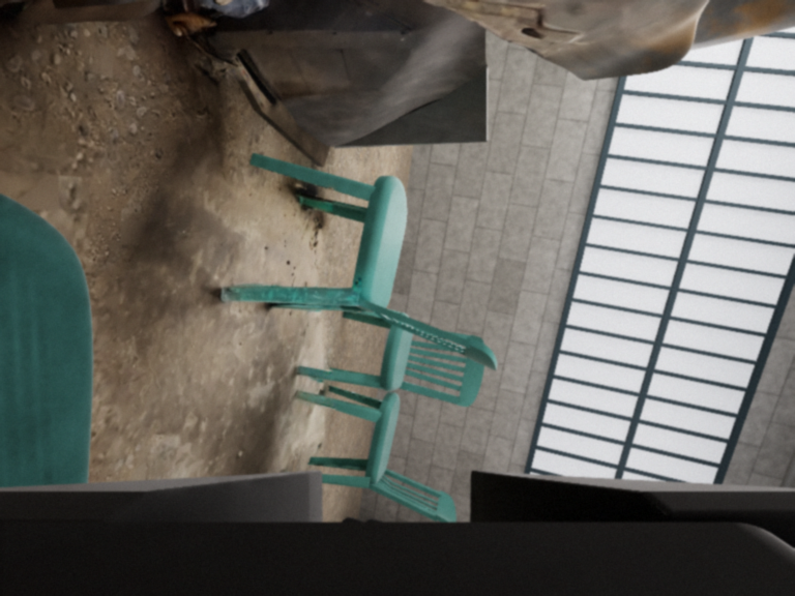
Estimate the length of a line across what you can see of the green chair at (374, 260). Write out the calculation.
Real span ~ 39.2 cm
Edge pixels: (361, 311), (396, 177)
Span in the image = sqrt((396 - 361)**2 + (311 - 177)**2) = 138 px
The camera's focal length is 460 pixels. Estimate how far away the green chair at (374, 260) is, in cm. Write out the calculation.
Depth = focal length * real span / span in the image = 460 * 39.2 / 138 = 130.7 cm
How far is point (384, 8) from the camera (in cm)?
83.4
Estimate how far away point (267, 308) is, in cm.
160.2
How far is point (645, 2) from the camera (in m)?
0.39
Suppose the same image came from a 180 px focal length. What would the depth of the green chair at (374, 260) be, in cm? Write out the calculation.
Depth = focal length * real span / span in the image = 180 * 39.2 / 138 = 51.1 cm
